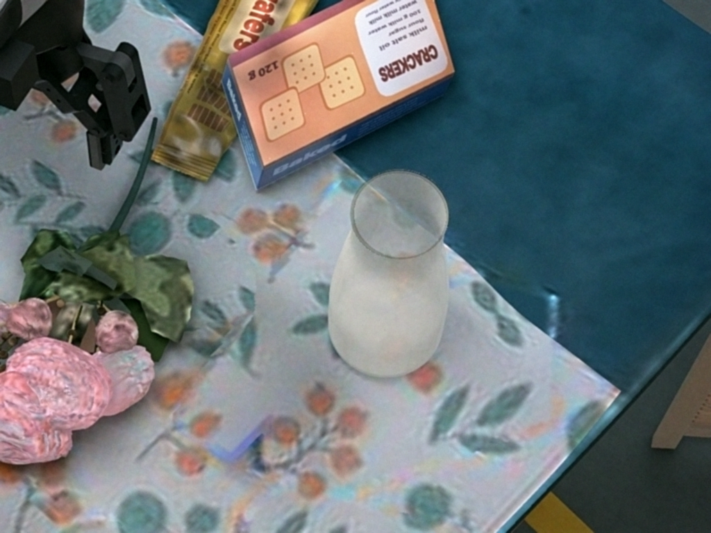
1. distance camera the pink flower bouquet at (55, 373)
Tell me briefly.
41.6 inches or so.
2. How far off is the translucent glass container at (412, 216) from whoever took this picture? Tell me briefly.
Around 42.2 inches.
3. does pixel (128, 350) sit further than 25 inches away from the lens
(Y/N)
Y
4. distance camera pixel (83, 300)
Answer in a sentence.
Pixel (83, 300) sits about 44.0 inches away.
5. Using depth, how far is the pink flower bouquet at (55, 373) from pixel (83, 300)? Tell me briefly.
3.0 inches or so.
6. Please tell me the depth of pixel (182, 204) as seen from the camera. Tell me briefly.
Maybe 47.5 inches.
